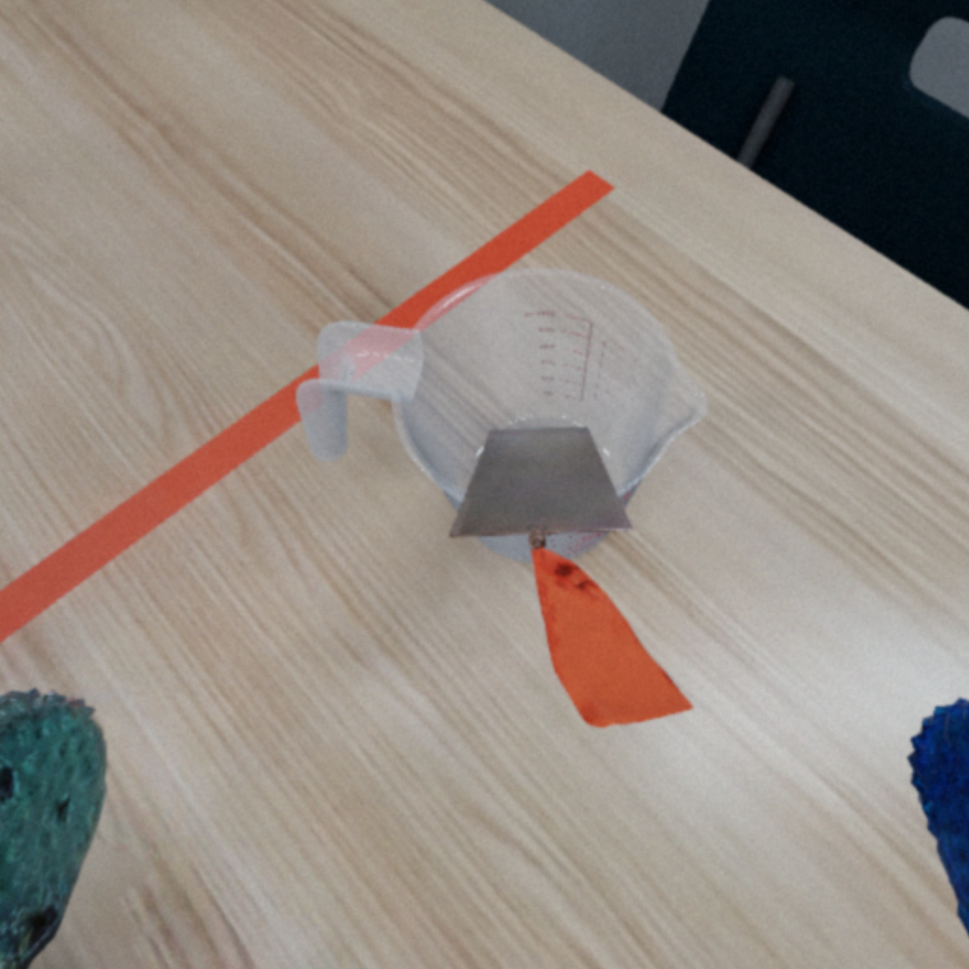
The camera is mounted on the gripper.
Which way is the point at (x=4, y=690) from the gripper, left or right? Use a full sentence.
Answer:
From the hand's current position, the point at (x=4, y=690) is to the left.
Right or left: which way to slide the gripper toward the point at (x=163, y=625)? Use a full sentence.
Answer:
With the gripper as reference, the point at (x=163, y=625) sits to the left.
Left of the end effector or right of it, where's the point at (x=426, y=891)? Use a full sentence.
Answer:
To center on the point at (x=426, y=891), the arm must translate left.
How much farther forward along the gripper's pointing direction is the metal sheet at (x=565, y=495) than the fingertips? Use a full sentence.
Answer:
The remaining forward travel before the fingers are even with the metal sheet at (x=565, y=495) is 11.7 centimetres.
Given the gripper's current pointing direction, how far ahead of the fingertips is the clear empty measuring cup at (x=529, y=360)? Use a full sentence.
Answer:
For the fingertips to be even with the clear empty measuring cup at (x=529, y=360), the arm must advance 21.7 centimetres.
In gripper-forward terms, how far away is the point at (x=426, y=891) from the tips? Use a full sentence.
Answer:
Looking down the gripper's axis, the fingertips are behind the point at (x=426, y=891) by 10.5 centimetres.
